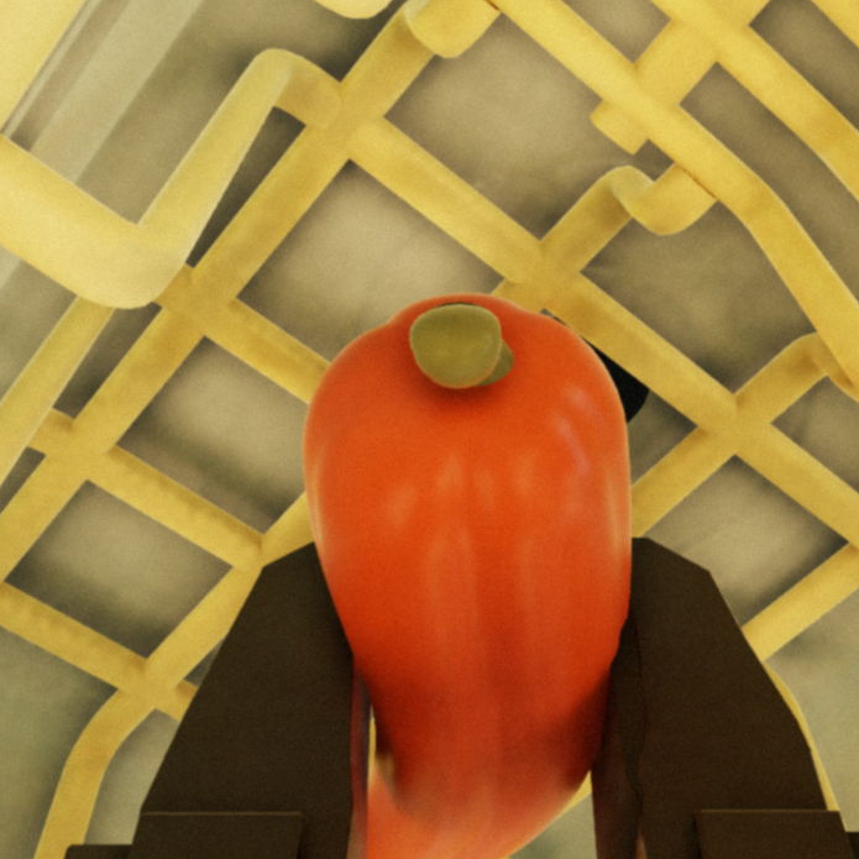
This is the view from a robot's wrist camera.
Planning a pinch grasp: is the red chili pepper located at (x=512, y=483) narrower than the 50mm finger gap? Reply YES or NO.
YES

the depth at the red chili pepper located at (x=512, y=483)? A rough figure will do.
About 4in.

